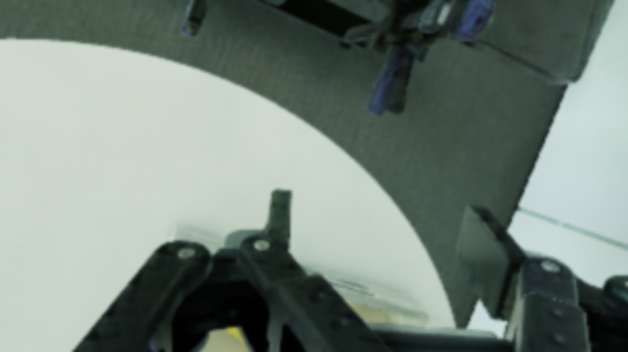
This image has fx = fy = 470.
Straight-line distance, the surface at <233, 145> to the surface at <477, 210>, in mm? 372 mm.
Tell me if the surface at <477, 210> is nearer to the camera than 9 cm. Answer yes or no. No.
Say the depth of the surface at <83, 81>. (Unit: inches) 17.8 in.
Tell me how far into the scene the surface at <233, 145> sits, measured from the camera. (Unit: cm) 50.3 cm.
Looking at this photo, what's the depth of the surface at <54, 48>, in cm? 44.0 cm.
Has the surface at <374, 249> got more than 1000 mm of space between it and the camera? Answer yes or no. No.
